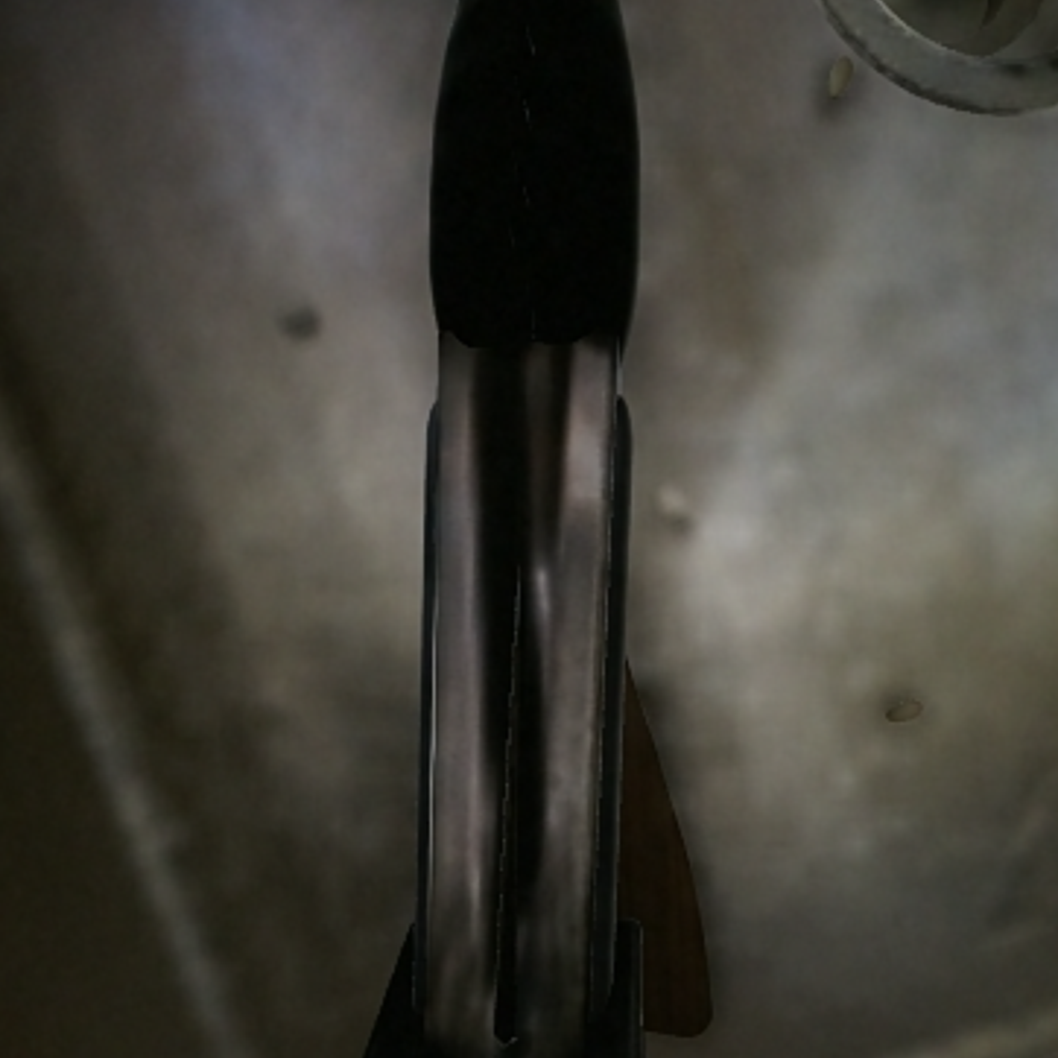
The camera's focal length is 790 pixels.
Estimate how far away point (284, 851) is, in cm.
20.0
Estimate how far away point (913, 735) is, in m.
0.209
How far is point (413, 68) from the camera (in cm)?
18.7
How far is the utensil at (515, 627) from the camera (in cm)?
12.1
